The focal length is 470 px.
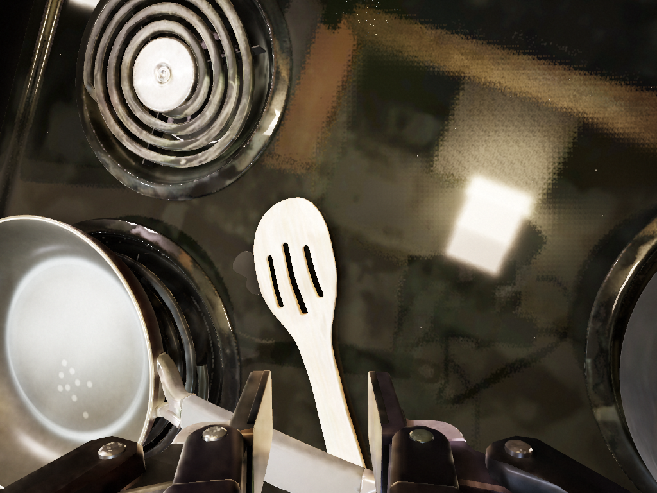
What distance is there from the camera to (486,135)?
11.64 inches

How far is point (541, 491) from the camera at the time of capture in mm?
82

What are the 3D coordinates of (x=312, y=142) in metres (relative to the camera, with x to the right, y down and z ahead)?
(-0.011, -0.072, 0.329)

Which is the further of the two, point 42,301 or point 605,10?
point 42,301

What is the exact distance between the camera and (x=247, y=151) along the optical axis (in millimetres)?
338

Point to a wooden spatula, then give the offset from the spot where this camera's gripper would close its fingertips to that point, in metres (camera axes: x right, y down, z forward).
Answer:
(305, 226), offset (-0.013, -0.061, 0.181)

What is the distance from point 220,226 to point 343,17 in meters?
0.17

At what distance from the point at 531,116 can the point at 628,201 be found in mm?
74

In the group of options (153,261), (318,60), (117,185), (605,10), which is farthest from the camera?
(153,261)

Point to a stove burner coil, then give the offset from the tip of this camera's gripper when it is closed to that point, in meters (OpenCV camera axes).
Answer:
(166, 60), offset (-0.116, -0.183, 0.200)

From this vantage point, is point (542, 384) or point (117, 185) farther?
point (117, 185)

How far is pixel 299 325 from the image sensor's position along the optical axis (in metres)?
0.33

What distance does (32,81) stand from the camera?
1.287ft

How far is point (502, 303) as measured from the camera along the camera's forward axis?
298mm

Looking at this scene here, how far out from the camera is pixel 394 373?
32.1 centimetres

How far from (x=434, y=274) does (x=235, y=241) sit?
146 millimetres

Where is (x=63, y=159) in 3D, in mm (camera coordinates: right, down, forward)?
(-220, -72, 393)

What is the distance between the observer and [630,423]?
0.25m

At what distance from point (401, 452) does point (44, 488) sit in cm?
6.3
